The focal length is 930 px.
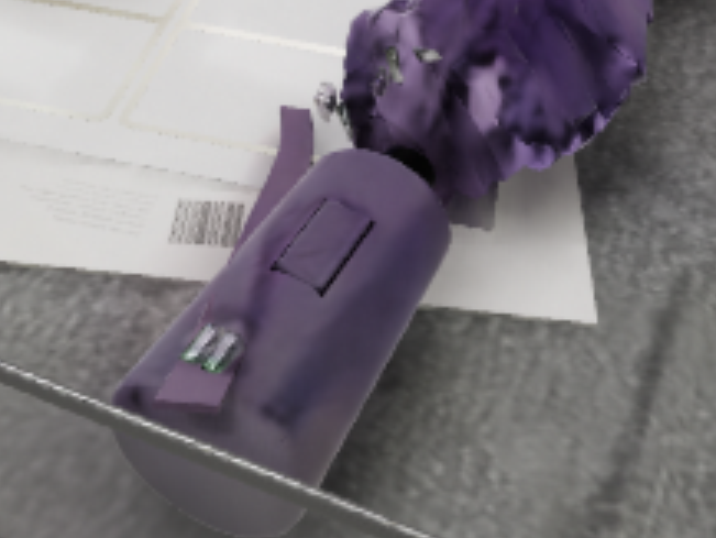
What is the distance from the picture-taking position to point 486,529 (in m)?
0.192

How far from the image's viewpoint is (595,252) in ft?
0.794

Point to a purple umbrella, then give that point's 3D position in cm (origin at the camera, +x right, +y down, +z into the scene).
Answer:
(301,305), at (-1.0, 0.6, 16.9)

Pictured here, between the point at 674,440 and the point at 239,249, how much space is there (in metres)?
0.103

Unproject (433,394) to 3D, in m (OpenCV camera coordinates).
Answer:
(0.017, 0.027, 0.210)

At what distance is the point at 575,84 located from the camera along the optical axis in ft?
0.758

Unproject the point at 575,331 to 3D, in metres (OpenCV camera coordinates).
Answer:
(0.052, 0.014, 0.225)

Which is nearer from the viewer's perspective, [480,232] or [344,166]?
[344,166]

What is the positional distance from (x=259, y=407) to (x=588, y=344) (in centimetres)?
9.8

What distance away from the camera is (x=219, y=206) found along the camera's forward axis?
240mm

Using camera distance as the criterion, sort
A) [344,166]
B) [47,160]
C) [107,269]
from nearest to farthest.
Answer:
[344,166], [107,269], [47,160]

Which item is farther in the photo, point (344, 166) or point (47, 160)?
point (47, 160)

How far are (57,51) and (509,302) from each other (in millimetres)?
154

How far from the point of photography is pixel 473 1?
221 mm

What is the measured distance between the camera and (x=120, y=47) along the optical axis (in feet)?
0.910

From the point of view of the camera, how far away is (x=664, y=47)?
1.006 ft

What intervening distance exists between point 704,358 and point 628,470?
41 mm

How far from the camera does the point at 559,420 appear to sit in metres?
0.209
